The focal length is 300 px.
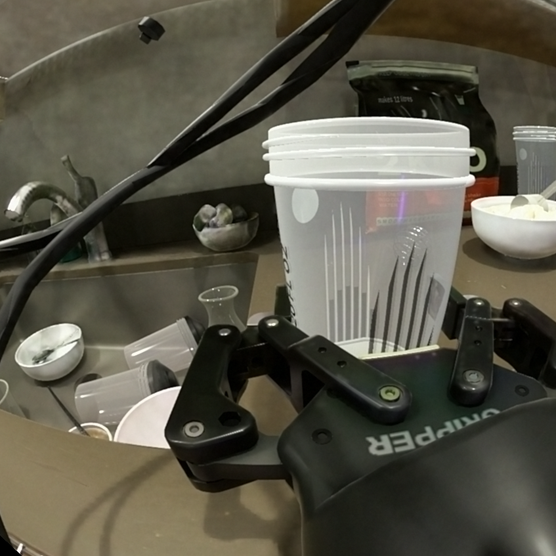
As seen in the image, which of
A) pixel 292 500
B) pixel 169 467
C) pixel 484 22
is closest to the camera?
pixel 292 500

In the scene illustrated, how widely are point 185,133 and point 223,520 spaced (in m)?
0.166

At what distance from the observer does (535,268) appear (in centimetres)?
27.7

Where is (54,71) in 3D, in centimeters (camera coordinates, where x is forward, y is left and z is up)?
(49.4, 62.2, 50.5)

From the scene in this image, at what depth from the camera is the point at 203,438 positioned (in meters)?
0.065

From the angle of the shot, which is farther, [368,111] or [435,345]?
[368,111]

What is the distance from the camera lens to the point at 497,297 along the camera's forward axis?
9.72 inches

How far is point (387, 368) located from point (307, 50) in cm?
66.2

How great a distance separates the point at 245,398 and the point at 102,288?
1.605 ft

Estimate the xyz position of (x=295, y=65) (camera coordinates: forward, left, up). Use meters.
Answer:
(0.518, -0.028, 0.449)

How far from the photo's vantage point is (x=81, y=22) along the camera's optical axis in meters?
0.390

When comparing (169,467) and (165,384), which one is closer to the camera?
(169,467)

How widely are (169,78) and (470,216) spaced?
2.298 ft

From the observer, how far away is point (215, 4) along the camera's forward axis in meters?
0.454

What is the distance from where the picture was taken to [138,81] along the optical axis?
1.721ft

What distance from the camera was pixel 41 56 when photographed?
462 mm

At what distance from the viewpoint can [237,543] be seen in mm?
100
